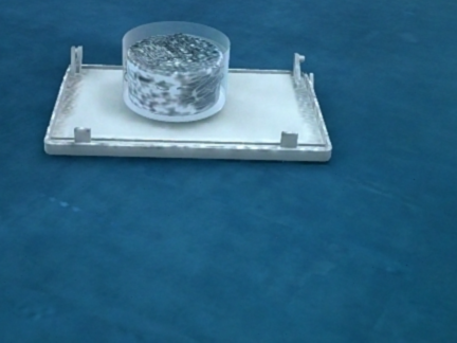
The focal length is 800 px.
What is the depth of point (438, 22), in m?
0.562
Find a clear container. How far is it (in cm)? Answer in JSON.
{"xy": [146, 89], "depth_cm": 41.1}
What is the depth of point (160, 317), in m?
0.298
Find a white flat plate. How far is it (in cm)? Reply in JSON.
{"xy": [95, 125], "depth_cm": 42.0}
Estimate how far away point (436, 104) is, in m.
0.452
